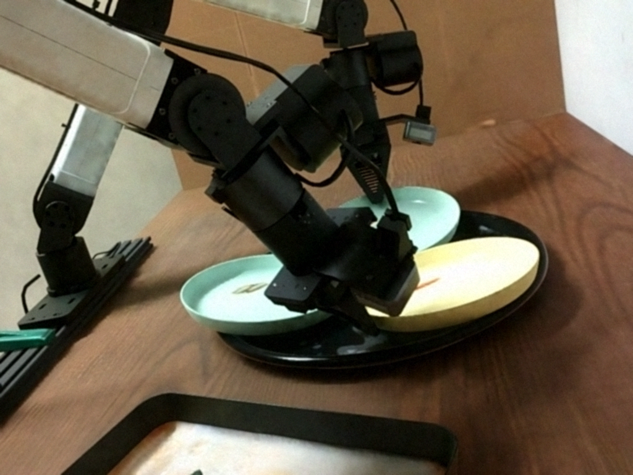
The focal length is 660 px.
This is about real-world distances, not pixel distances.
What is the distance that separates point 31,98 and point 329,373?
43.21 inches

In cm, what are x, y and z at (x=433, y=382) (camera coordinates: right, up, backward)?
(9.5, -11.8, -53.5)

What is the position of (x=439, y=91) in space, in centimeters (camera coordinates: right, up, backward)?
(24.0, 28.5, -128.7)

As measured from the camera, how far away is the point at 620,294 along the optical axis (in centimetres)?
59.7

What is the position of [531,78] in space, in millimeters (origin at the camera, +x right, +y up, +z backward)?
(414, 306, -1263)

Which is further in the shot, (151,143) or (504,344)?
(151,143)

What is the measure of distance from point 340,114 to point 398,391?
22.8 centimetres

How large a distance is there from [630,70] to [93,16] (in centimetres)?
73.7

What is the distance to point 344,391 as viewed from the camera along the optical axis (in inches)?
21.80

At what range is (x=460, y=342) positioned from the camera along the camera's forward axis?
583mm

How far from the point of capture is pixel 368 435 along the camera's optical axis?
0.440 m

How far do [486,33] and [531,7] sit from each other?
0.293ft

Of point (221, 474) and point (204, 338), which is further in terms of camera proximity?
point (204, 338)

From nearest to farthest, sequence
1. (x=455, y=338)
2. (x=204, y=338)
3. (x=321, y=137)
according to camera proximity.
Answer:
(x=321, y=137)
(x=455, y=338)
(x=204, y=338)

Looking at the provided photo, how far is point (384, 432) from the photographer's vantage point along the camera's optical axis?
43.3 centimetres

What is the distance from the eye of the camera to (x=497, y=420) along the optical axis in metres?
0.473

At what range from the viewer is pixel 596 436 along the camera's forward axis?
1.426ft

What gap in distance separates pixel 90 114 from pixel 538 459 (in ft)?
2.077

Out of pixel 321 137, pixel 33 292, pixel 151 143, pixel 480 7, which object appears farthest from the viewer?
pixel 33 292

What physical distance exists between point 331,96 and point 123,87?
6.34 inches

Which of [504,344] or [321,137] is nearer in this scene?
[321,137]

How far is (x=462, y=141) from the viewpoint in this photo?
1248 millimetres

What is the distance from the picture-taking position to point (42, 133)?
141.9 cm
